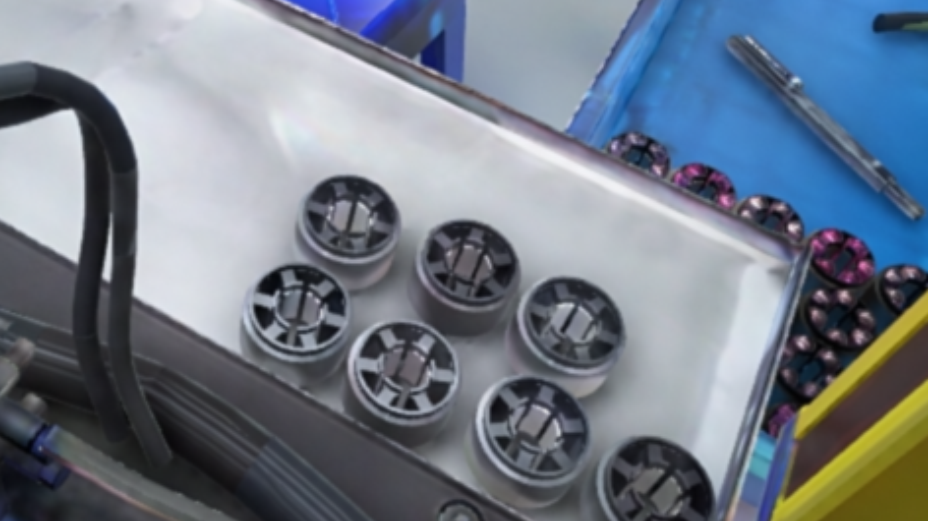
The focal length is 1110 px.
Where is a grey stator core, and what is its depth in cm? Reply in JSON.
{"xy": [494, 435], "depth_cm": 33.2}
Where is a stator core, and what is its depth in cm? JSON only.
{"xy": [329, 339], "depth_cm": 35.7}
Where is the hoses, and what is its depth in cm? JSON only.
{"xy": [118, 138], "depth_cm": 22.5}
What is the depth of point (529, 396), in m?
0.351
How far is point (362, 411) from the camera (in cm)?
33.8
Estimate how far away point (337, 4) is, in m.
0.987
